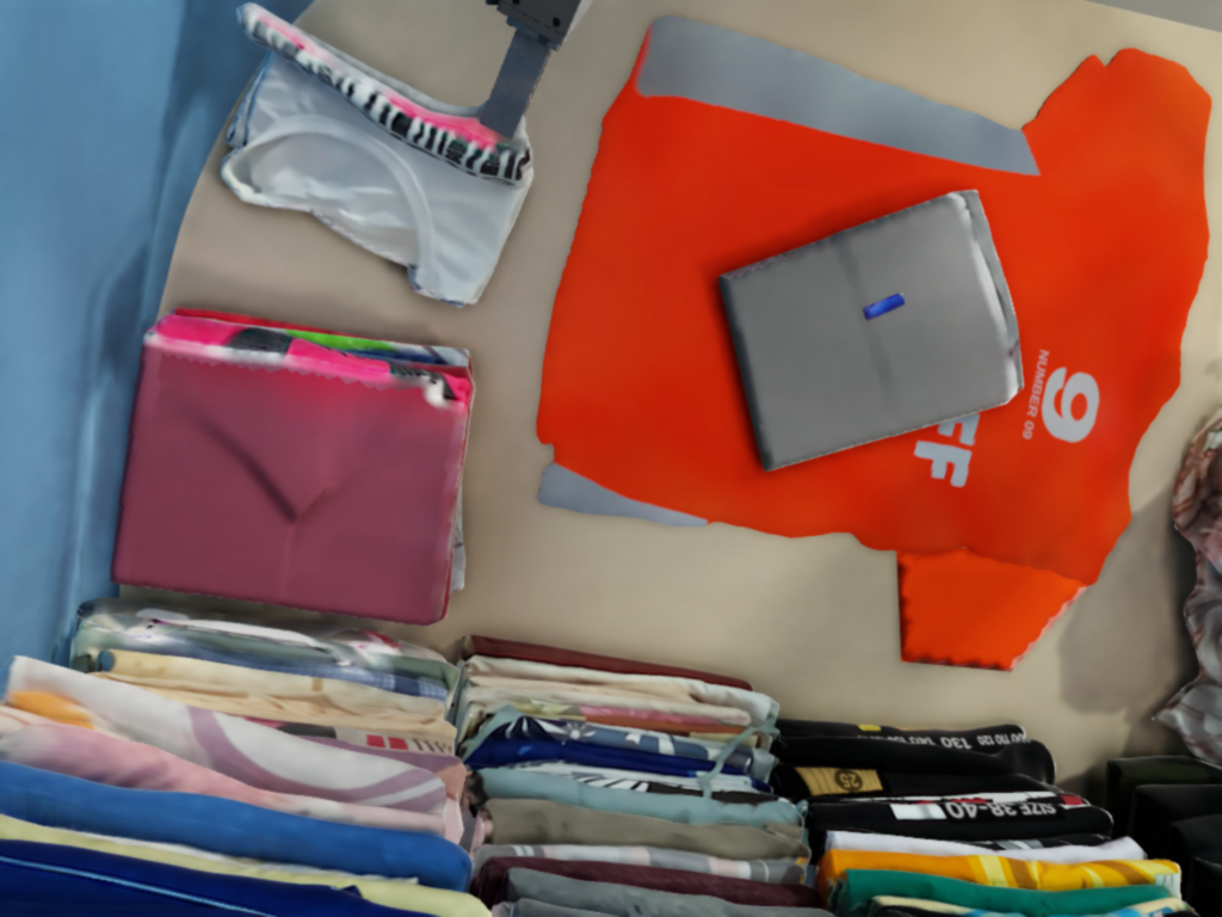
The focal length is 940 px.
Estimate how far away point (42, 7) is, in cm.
56.9
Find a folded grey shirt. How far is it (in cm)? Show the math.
Position in the image: (825, 350)
Edges: (738, 366), (1008, 290)
Span in the image = √((1008 - 738)² + (366 - 290)²) = 280 px
Real span ≈ 25.5 cm
Depth = focal length · real span / span in the image = 940 · 25.5 / 280 = 85.6 cm
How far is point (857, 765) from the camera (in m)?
0.825
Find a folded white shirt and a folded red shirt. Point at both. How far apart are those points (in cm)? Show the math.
Folded white shirt: pixel (432, 180), depth ≈ 76.8 cm
Folded red shirt: pixel (252, 413), depth ≈ 72.6 cm
Difference in the image plane ≈ 23.4 cm
Depth difference = 76.8 - 72.6 = 4.2 cm
Straight-line distance = √(difference in the image plane² + depth difference²) = √(23.4² + 4.2²) = 23.8 cm
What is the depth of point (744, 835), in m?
0.703
